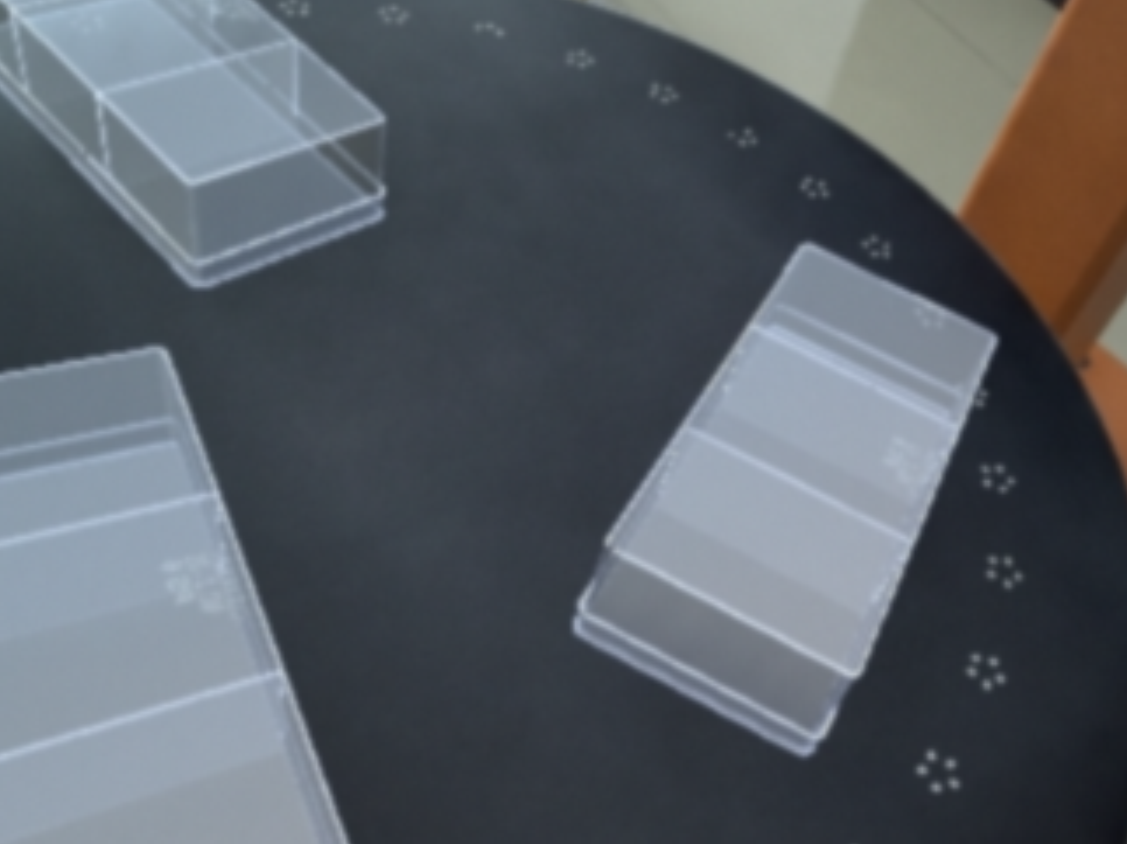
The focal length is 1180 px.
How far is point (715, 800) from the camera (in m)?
0.411
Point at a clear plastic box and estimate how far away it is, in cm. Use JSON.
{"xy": [827, 432], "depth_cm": 46.2}
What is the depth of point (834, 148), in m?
0.691
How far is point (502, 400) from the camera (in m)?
0.506
